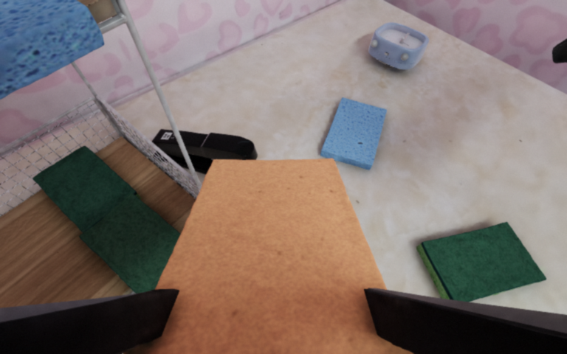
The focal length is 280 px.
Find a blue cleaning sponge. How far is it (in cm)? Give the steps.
Location: (356, 129)
Opposite edges: (330, 126), (378, 140)
Apparent span = sqrt((378 - 330)^2 + (140 - 126)^2) = 50 px
Real span ≈ 7.3 cm
Depth = focal length * real span / apparent span = 280 * 7.3 / 50 = 40.9 cm
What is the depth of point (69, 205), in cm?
32.1
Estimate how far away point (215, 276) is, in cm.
8.3
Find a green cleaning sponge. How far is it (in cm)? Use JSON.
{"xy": [97, 189], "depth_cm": 33.4}
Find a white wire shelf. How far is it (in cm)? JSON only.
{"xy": [115, 22], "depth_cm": 14.4}
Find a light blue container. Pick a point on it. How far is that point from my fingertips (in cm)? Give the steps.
Where the fingertips would meet: at (272, 311), depth ≈ 8.5 cm
Light blue container: at (390, 37), depth ≈ 48.5 cm
Forward = object depth - fingertip depth = 48.5 - 8.5 = 40.0 cm
Right of the fingertips ≈ 19.1 cm
Down from the fingertips ≈ -28.7 cm
Straight-line distance = sqrt(forward^2 + right^2 + down^2) = sqrt(40.0^2 + 19.1^2 + (-28.7)^2) = 52.8 cm
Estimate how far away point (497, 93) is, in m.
0.486
